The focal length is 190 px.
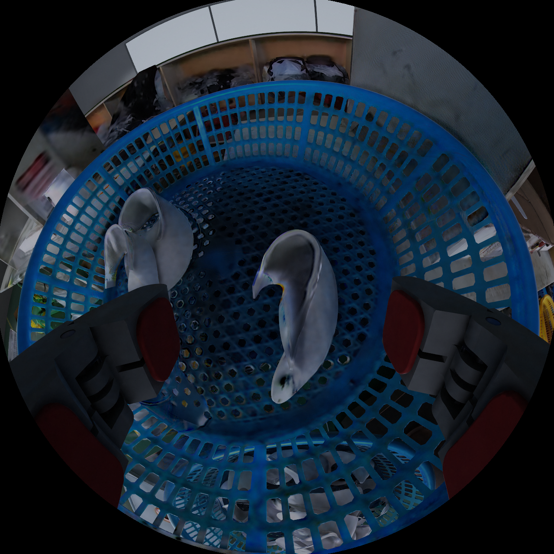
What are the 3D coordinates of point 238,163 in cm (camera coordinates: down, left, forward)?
(-19.6, 6.7, 29.3)

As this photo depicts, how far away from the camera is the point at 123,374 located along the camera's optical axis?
0.05 m

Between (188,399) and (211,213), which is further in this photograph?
(211,213)

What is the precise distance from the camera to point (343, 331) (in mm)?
174

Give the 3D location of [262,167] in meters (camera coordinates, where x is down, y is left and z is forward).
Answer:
(-0.176, 0.024, 0.278)

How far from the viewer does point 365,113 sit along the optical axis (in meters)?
0.16

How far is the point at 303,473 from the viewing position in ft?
0.30

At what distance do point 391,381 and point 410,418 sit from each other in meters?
0.04

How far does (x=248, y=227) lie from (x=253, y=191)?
0.06 meters

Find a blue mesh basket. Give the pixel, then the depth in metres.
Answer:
(358, 375), 0.156 metres

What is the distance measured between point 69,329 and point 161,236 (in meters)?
0.21

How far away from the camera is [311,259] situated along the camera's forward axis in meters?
0.15

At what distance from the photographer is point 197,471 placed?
0.20 metres

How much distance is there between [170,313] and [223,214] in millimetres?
193

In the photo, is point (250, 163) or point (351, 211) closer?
point (351, 211)

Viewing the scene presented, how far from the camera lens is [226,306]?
0.19 m

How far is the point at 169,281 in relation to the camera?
0.677 feet

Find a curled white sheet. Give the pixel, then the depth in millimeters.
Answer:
(298, 315), 129 millimeters

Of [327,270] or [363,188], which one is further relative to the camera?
[363,188]
